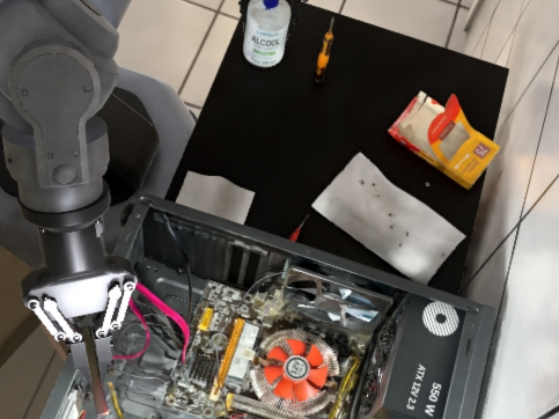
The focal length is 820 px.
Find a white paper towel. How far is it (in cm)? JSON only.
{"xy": [402, 236], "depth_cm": 109.8}
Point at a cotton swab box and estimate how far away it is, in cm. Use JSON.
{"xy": [424, 130], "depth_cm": 120.5}
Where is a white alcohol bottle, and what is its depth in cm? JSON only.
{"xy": [260, 21], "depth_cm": 112.6}
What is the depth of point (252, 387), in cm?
95.7
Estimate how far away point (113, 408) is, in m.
0.969
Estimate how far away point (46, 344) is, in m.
1.788
